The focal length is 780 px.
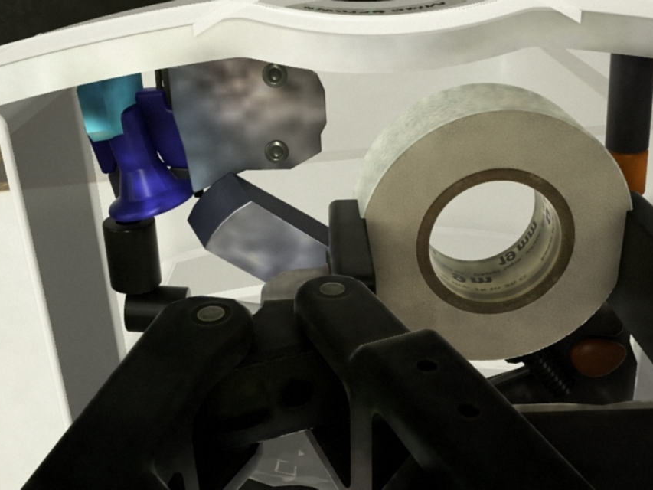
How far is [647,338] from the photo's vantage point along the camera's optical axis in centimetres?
14.4

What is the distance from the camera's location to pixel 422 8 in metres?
0.167

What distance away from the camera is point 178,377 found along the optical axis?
10.0 cm

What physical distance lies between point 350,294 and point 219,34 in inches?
2.33

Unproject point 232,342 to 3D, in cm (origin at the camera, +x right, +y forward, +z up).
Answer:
(-1.3, 10.9, -1.4)

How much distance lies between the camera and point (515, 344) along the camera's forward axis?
16.2cm

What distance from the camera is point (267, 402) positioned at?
0.383 ft

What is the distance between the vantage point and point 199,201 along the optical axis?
0.617 ft

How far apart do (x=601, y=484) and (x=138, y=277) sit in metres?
0.140

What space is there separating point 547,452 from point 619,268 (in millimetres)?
86

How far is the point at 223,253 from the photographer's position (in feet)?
0.623

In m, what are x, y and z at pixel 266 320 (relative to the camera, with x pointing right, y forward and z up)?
(-0.009, 0.123, -0.012)

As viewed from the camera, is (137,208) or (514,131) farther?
(137,208)

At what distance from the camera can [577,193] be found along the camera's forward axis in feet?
0.488

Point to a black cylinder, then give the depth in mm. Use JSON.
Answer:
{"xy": [135, 269], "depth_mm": 198}

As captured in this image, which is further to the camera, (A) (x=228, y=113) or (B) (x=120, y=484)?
(A) (x=228, y=113)

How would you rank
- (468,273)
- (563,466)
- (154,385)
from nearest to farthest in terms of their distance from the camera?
(563,466) → (154,385) → (468,273)

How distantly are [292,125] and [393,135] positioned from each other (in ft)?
0.120
